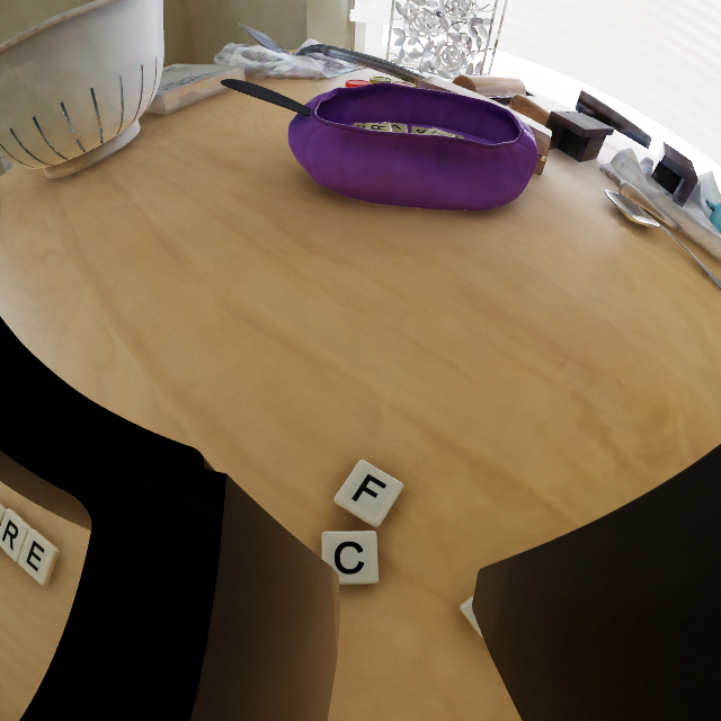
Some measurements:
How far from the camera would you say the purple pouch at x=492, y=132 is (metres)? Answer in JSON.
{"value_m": 0.248}

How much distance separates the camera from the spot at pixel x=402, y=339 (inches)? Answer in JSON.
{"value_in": 6.5}

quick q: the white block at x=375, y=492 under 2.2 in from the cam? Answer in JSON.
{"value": false}

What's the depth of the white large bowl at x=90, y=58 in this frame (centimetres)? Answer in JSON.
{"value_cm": 16.2}

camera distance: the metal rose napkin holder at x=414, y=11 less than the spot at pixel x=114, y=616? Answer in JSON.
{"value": false}

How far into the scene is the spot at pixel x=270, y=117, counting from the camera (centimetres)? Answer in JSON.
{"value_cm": 30.6}

